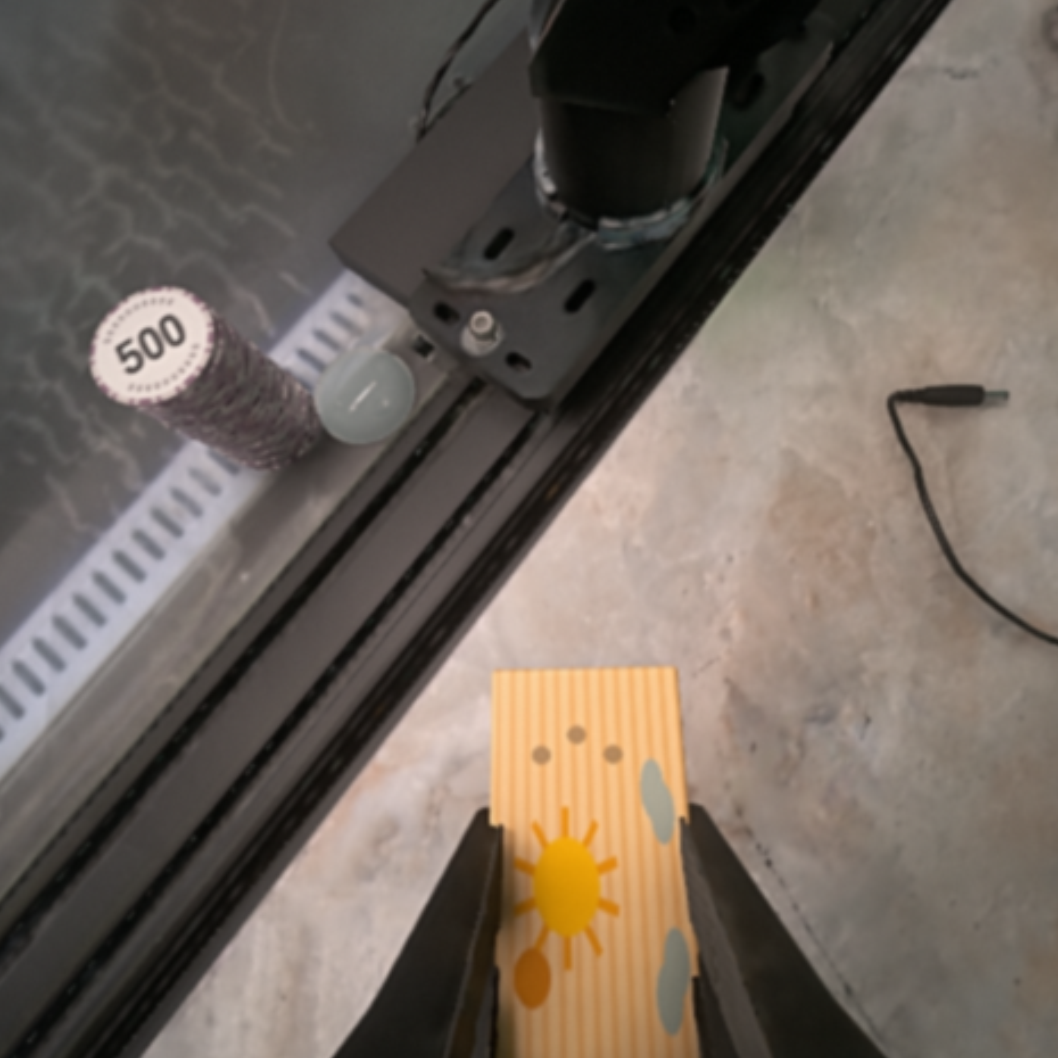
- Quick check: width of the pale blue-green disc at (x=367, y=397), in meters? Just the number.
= 0.04
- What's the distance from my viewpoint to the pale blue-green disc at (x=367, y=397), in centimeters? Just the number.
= 24
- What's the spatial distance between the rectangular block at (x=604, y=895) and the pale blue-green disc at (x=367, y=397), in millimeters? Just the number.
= 197
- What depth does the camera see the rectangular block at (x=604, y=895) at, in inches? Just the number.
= 3
